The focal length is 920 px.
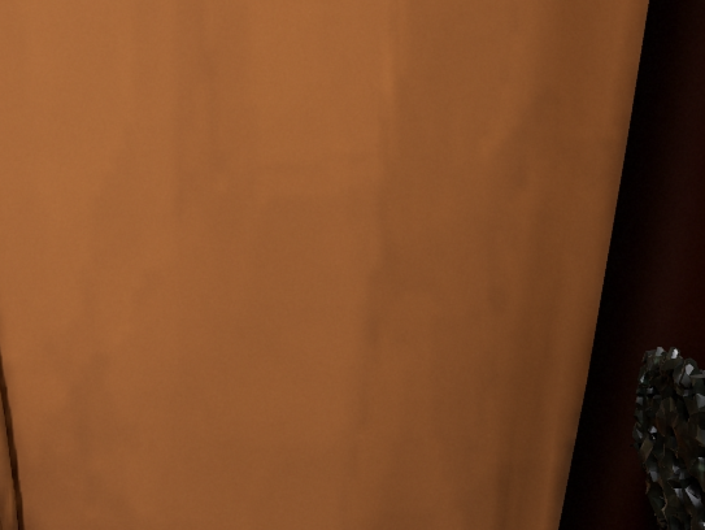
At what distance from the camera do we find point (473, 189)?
0.349 ft

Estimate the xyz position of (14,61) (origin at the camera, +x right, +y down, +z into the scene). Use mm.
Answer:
(-36, -21, 96)

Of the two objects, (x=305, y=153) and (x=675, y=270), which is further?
(x=675, y=270)

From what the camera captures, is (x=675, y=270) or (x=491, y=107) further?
(x=675, y=270)

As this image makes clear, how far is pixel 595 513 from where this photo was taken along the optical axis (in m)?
0.167

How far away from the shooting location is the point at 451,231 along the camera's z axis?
108mm

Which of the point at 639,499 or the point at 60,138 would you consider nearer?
the point at 60,138

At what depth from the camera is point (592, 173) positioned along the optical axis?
11.6 centimetres

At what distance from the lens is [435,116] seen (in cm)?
10.1

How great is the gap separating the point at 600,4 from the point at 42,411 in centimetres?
8.3

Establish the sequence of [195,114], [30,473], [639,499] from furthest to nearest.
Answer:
[639,499] > [30,473] > [195,114]

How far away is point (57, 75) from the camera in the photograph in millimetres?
96

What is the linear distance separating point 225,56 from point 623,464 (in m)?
0.100

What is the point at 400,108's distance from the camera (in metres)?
0.100

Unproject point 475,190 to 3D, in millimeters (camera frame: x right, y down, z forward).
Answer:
(14, -9, 107)

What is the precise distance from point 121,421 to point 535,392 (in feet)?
0.182

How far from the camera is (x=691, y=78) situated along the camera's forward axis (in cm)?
12.8

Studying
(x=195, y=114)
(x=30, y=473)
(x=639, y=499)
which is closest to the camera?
(x=195, y=114)

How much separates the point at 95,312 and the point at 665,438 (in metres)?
0.074

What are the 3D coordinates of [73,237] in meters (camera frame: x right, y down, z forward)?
(-0.032, -0.003, 0.103)

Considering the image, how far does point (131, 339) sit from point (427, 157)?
0.134ft

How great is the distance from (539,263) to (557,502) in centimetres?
4.4

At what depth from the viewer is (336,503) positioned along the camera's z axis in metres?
0.121
